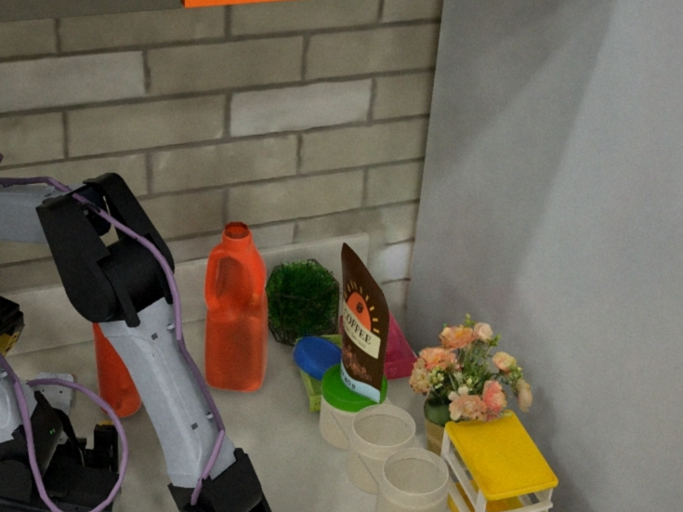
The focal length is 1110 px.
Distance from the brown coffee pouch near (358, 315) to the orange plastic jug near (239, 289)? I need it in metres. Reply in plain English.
Roughly 0.18 m.

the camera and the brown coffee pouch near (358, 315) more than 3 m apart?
No

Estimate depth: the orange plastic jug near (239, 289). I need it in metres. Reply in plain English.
Roughly 1.45 m from the viewpoint.

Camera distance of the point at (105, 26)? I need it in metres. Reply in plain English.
Depth: 1.37 m.

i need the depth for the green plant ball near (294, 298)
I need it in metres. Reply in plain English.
Approximately 1.57 m.

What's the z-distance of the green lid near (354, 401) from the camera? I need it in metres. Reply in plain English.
About 1.39 m.

